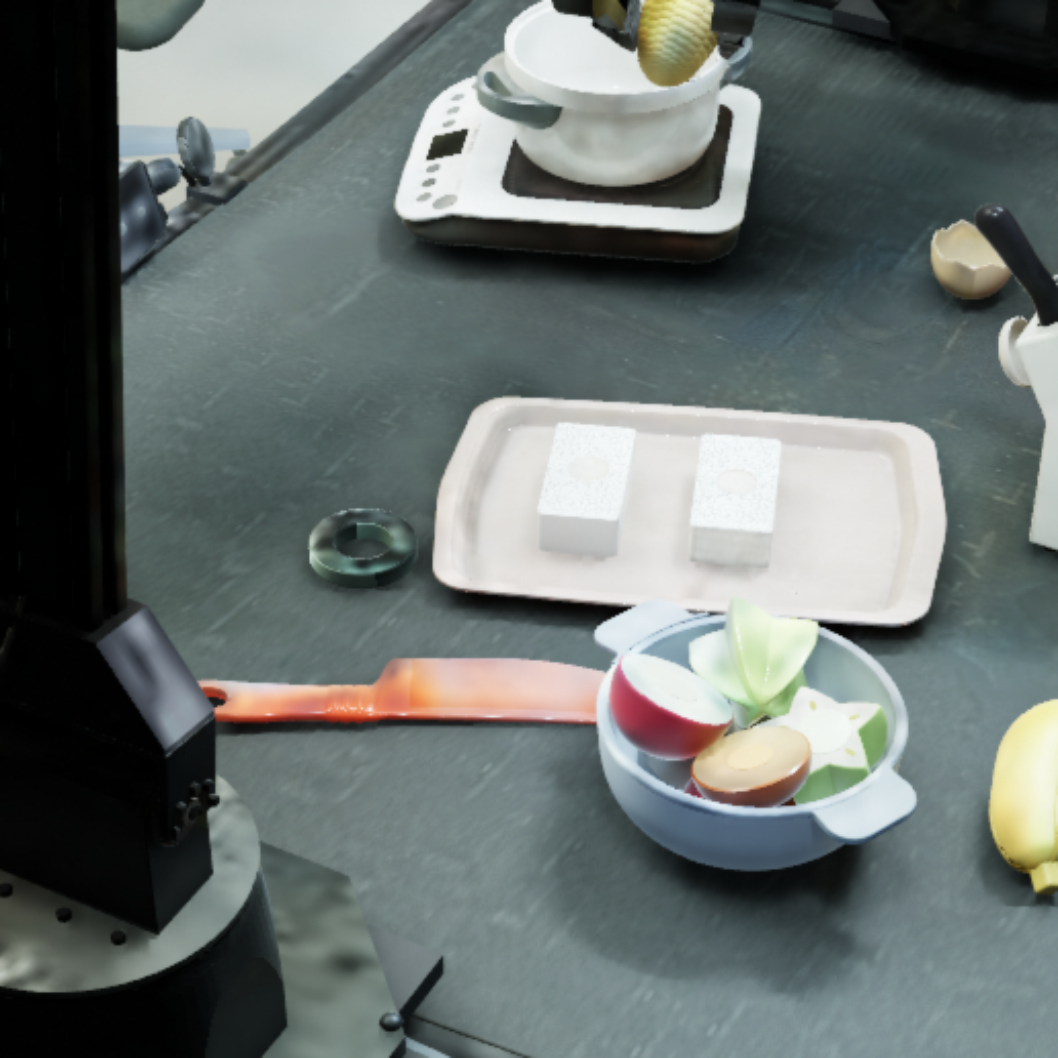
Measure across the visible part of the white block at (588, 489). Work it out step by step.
Physical size ~ 4.1 cm
Edges: (543, 481), (629, 498)
Apparent size = sqrt((629 - 543)**2 + (498 - 481)**2) = 88 px
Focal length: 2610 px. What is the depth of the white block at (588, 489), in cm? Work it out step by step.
Depth = focal length * physical size / apparent size = 2610 * 4.1 / 88 = 121.6 cm
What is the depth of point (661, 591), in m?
1.15
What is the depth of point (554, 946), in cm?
99.3
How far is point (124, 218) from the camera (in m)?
1.32
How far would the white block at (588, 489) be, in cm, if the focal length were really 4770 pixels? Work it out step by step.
Depth = focal length * physical size / apparent size = 4770 * 4.1 / 88 = 222.2 cm
